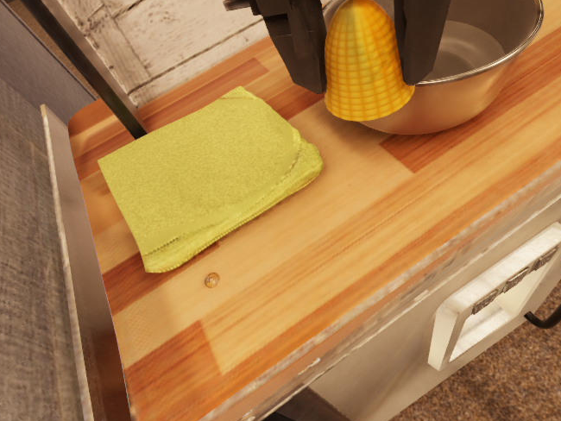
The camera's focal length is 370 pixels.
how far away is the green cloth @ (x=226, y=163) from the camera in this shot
222 mm
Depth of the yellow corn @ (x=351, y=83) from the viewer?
144 mm
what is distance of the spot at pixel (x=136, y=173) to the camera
237 mm
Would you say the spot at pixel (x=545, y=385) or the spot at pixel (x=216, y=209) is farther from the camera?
the spot at pixel (x=545, y=385)
